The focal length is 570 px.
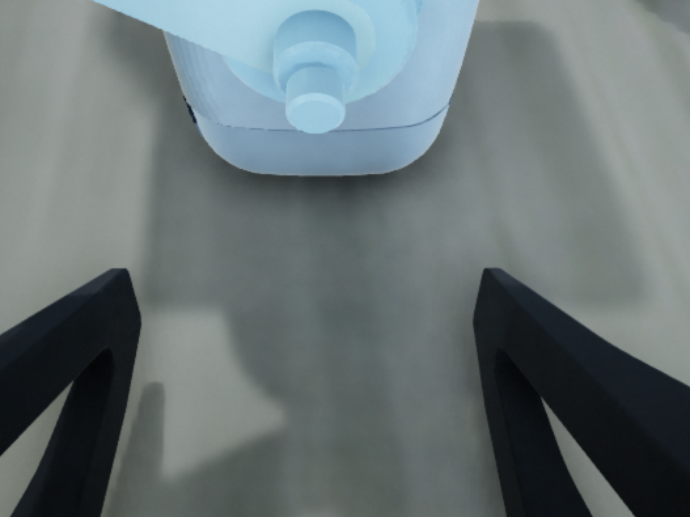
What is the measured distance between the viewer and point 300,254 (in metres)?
0.13

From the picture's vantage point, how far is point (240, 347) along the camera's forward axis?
12.3 cm

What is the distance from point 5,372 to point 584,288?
0.377 ft

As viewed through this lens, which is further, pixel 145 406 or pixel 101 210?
pixel 101 210

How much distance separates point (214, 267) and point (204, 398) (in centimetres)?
3.0

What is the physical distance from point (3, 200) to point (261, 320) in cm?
7.2

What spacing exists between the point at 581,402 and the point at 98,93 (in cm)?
14.2

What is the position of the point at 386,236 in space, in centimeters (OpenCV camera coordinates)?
(1.0, -0.5, 13.6)

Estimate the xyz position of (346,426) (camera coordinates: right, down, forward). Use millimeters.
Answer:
(0, 34, 116)

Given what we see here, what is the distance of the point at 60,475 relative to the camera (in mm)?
87

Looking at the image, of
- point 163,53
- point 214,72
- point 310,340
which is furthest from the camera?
point 163,53

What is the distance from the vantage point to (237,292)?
0.13 meters

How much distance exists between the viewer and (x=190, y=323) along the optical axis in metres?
0.12

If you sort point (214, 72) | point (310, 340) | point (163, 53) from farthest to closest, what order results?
point (163, 53) > point (310, 340) > point (214, 72)

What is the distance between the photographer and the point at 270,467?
0.11 meters

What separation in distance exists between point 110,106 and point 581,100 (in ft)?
0.42

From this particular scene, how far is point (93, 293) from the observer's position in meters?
0.09

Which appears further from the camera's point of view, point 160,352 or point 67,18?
point 67,18

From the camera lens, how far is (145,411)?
0.12 metres

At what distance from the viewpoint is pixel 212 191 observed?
14.0 cm

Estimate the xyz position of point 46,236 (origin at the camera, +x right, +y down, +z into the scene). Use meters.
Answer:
(-0.071, -0.005, 0.133)

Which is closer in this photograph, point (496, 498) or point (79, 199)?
point (496, 498)

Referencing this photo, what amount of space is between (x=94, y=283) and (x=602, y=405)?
7.6 centimetres
